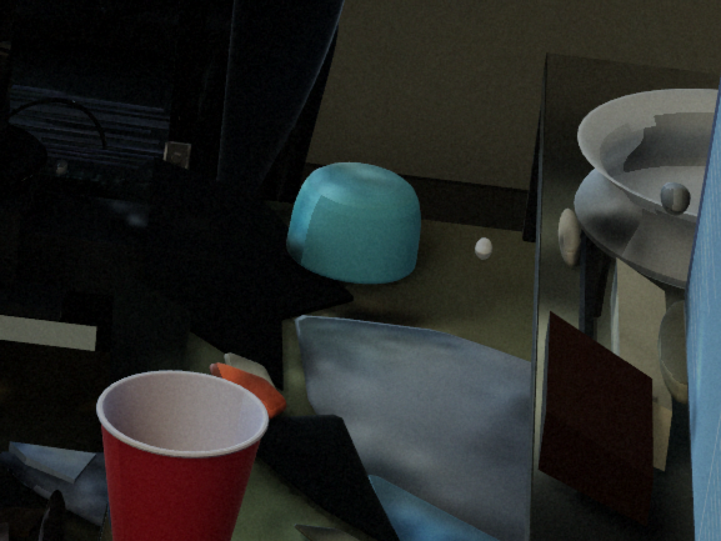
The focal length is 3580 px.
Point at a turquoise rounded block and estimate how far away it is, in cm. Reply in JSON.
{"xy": [364, 228], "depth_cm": 250.5}
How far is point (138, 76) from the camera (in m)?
2.968
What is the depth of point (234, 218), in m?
2.591
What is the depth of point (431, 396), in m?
2.370
